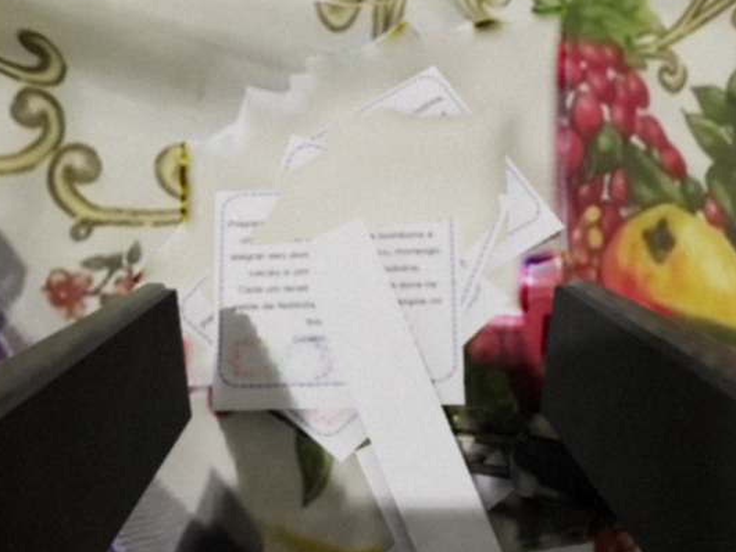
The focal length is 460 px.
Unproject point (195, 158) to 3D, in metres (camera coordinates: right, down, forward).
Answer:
(-0.046, -0.031, 0.123)

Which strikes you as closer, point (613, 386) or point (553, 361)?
point (613, 386)

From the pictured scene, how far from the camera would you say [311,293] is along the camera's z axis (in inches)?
4.54

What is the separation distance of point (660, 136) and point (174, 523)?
16.0 centimetres

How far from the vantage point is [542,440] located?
0.113 m

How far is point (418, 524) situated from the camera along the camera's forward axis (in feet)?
0.358

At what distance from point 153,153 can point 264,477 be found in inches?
3.51

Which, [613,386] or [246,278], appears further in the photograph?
[246,278]

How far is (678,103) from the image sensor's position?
13.1 cm

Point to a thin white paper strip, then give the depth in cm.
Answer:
[431, 459], 10.9 cm

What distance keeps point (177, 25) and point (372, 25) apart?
46 millimetres

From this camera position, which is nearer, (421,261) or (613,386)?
(613,386)

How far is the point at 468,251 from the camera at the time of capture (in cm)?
11.7

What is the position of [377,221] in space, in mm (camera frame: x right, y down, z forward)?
(2, -14, 116)

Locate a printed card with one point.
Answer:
[265, 287]

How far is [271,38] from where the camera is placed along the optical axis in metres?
0.110

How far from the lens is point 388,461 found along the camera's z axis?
0.363 ft

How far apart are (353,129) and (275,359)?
0.200 ft

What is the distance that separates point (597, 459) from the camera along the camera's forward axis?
0.074 meters
